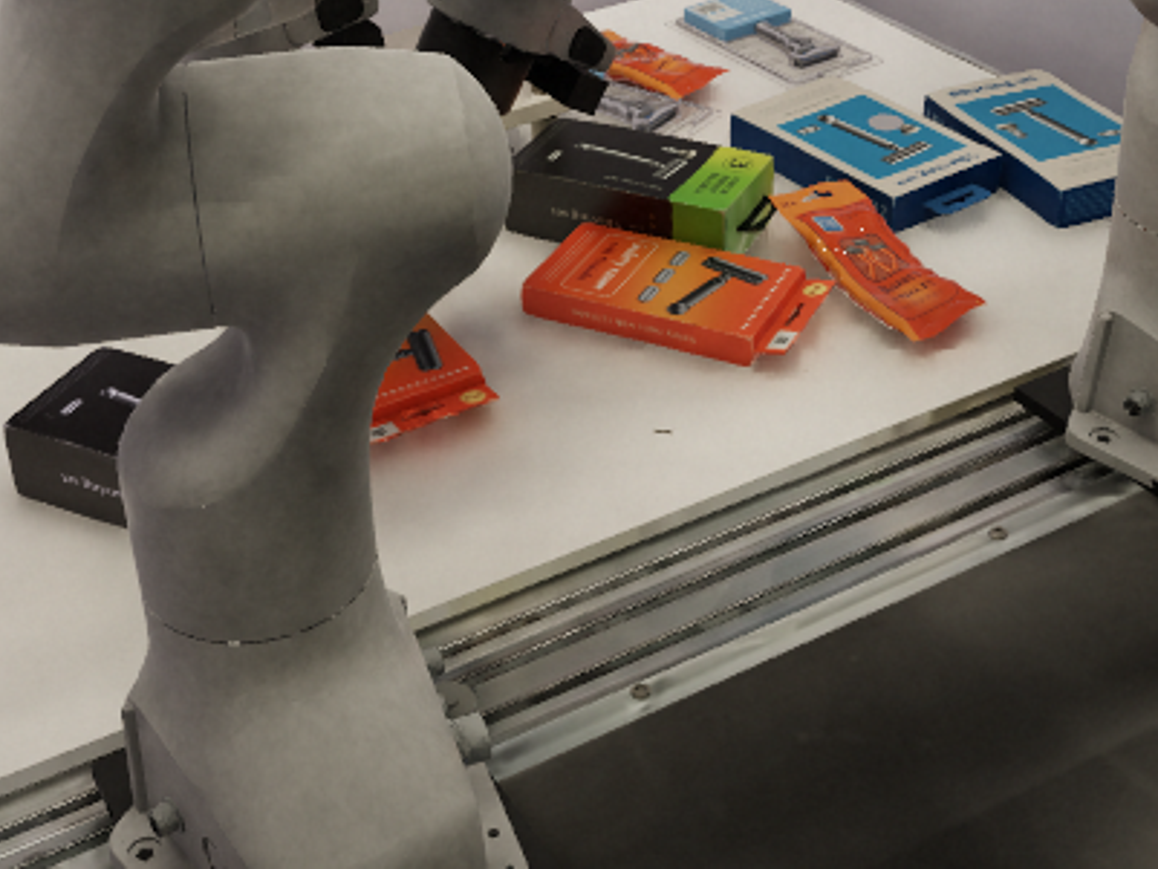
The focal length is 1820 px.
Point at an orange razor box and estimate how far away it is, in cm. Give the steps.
Location: (746, 298)
Edge pixels: (537, 266), (805, 324)
Span in pixels = sqrt((805 - 537)^2 + (324 - 266)^2) = 274 px
True span ≈ 19.7 cm
Depth = focal length * true span / span in pixels = 1820 * 19.7 / 274 = 130.9 cm
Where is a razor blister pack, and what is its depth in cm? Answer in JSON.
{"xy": [746, 15], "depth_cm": 170.2}
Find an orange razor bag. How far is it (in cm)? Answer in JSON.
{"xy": [856, 269], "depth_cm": 128.0}
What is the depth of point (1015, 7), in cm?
164.1
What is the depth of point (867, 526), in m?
1.066
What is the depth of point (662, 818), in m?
0.878
